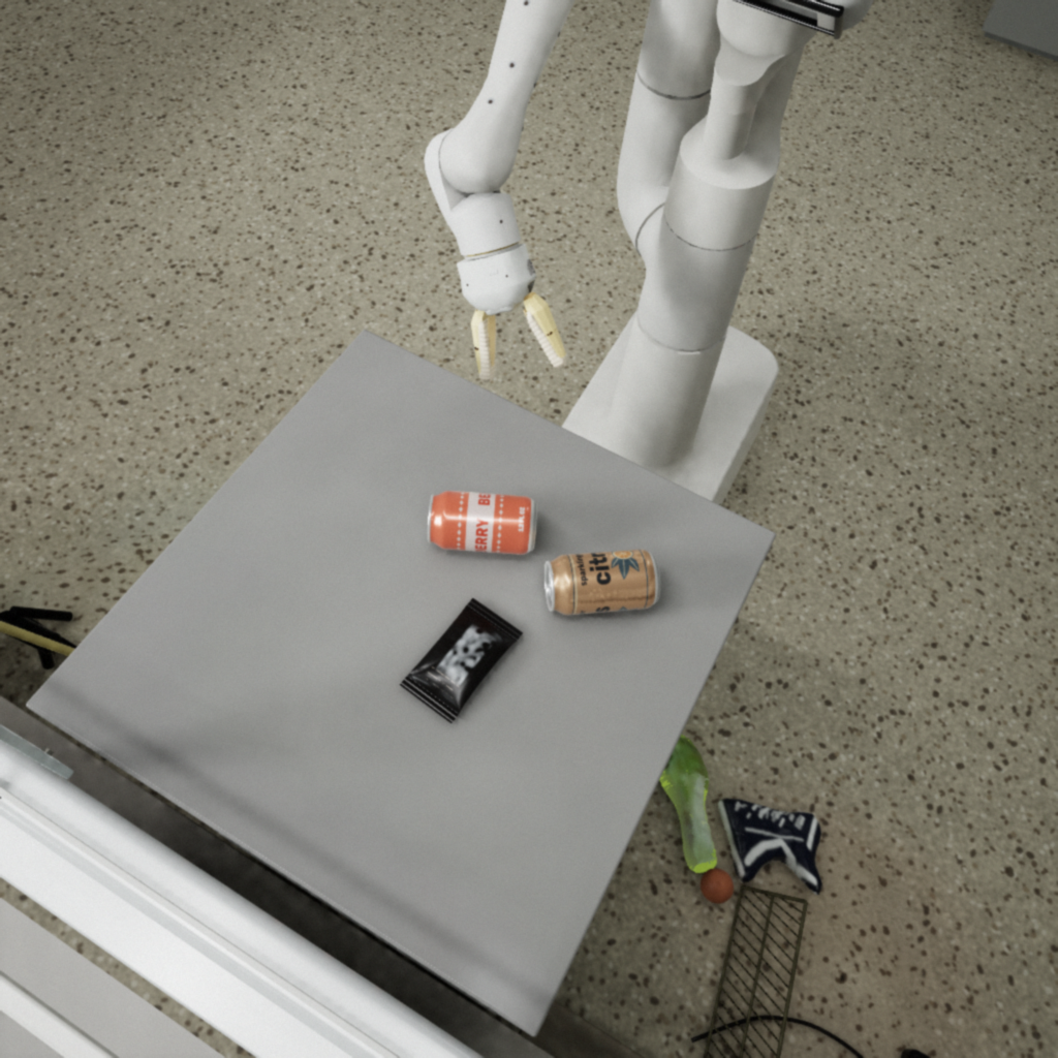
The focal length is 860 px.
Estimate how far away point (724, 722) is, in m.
1.798
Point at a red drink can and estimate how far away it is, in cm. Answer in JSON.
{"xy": [494, 531], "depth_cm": 92.4}
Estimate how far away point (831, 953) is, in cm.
159.6
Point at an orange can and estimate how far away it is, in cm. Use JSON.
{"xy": [598, 582], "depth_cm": 89.7}
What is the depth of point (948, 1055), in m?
1.527
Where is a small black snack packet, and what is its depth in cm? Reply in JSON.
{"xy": [463, 639], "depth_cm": 90.1}
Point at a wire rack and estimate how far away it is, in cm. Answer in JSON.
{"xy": [733, 929], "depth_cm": 159.2}
